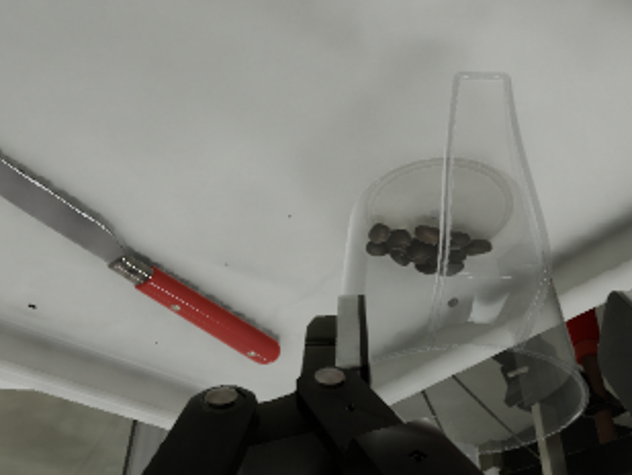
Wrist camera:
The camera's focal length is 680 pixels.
> Tell me the horizontal and vertical moves to align the end effector with the spot at pixel <581, 191>. Use millimetres.
right by 55 mm, up by 8 mm
> Please estimate the fingertips' distance from the red handled knife located at <209, 316>. Use millimetres.
around 172 mm
> what's the forward distance to the spot at pixel <581, 191> from the fingertips along the gripper's axis
Use millimetres.
around 95 mm
